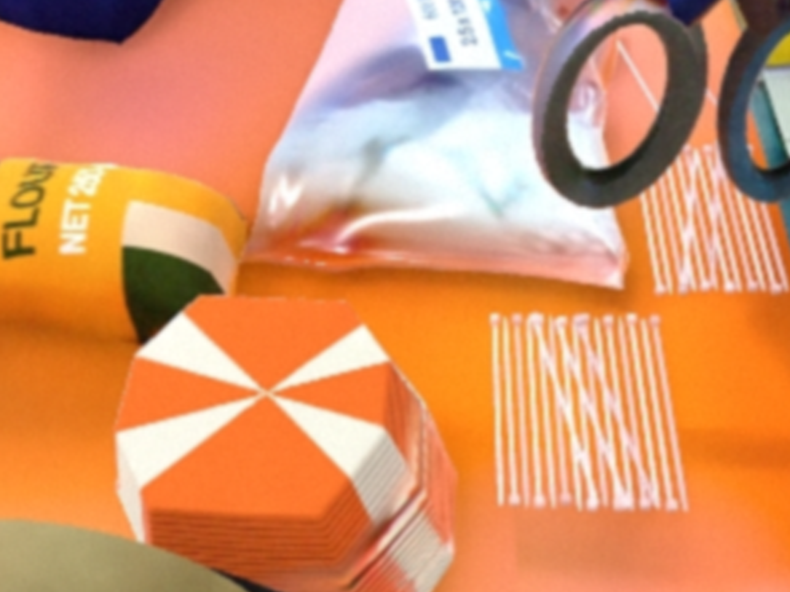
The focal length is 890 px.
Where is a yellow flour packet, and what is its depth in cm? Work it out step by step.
Pixel: (100, 220)
Edges: (81, 334), (104, 163)
Span in pixels = sqrt((104 - 81)**2 + (334 - 163)**2) = 173 px
Physical span ~ 8.4 cm
Distance = focal length * physical span / span in pixels = 890 * 8.4 / 173 = 43.2 cm
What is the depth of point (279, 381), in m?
0.297
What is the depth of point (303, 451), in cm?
28.1
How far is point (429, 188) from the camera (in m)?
0.432
